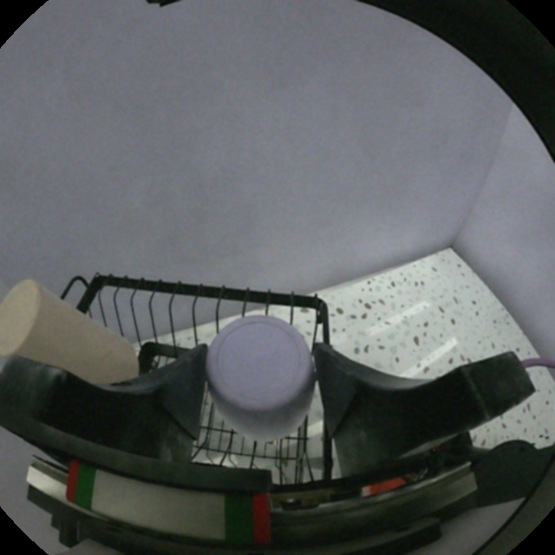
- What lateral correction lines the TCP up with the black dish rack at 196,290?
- That's 6.7 centimetres to the left.
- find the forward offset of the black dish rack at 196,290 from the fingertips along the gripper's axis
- Something like 9.8 centimetres.
